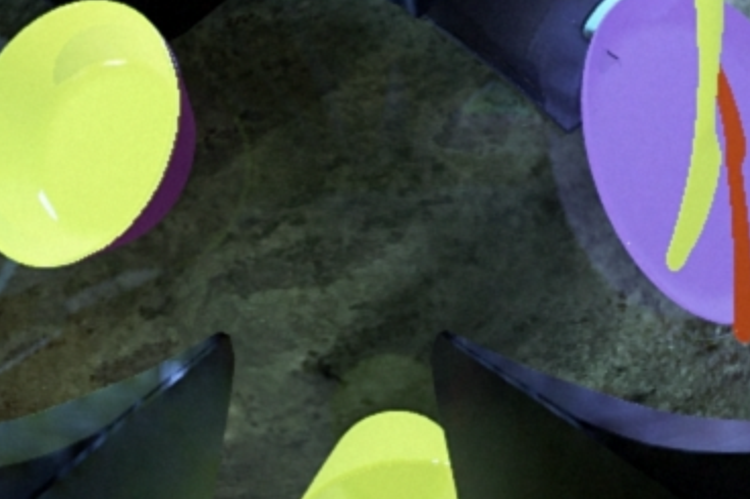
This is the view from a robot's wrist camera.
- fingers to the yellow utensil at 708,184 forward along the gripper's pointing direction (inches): 3.5
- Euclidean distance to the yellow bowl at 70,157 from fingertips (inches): 7.3
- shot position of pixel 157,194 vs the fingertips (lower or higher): higher
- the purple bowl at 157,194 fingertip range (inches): 3.9
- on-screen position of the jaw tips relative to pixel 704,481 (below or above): above
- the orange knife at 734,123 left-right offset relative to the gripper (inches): 8.8 to the right
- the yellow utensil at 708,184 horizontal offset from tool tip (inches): 7.7 to the right
